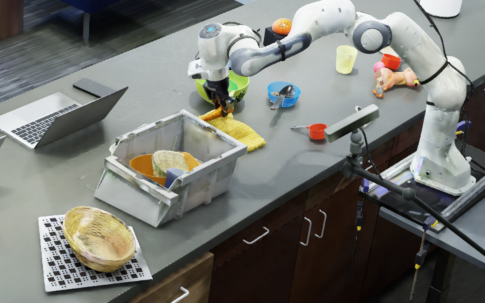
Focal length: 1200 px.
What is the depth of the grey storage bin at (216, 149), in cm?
367.2
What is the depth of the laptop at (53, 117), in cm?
375.7
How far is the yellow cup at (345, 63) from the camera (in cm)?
458.6
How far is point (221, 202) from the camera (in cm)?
360.2
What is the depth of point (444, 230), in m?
3.756
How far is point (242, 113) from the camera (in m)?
4.067
